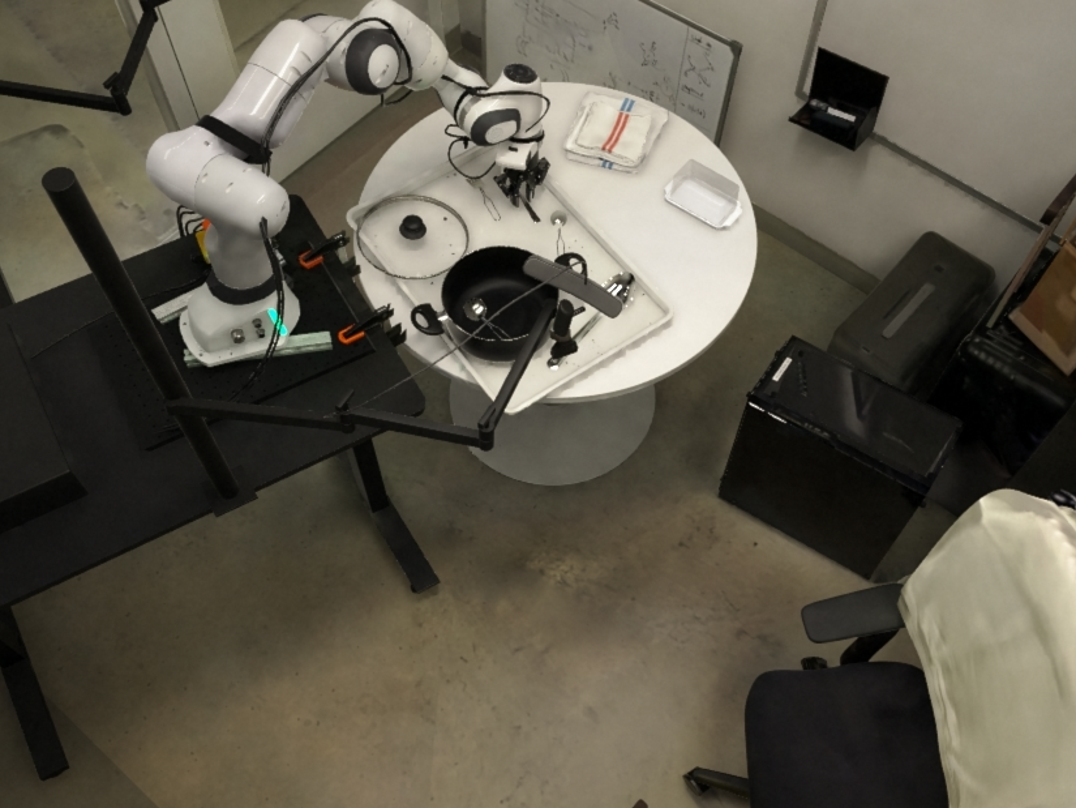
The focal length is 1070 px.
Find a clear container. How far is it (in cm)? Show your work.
Position in the image: (704, 195)
Endpoints: (674, 175), (735, 209)
Apparent span = sqrt((735 - 674)^2 + (209 - 175)^2) = 70 px
Actual span: about 16.1 cm
Distance from the camera = focal length * actual span / apparent span = 1070 * 16.1 / 70 = 246.1 cm
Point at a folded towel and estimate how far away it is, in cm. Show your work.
Position in the image: (590, 127)
Endpoints: (575, 122), (644, 142)
Apparent span = sqrt((644 - 575)^2 + (142 - 122)^2) = 72 px
Actual span: about 17.5 cm
Distance from the camera = focal length * actual span / apparent span = 1070 * 17.5 / 72 = 260.1 cm
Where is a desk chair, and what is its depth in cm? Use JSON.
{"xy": [1023, 584], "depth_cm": 178.2}
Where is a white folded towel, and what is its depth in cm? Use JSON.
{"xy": [663, 115], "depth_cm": 253.8}
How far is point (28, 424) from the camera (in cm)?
186.4
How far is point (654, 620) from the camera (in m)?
2.73
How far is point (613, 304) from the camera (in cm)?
159.6
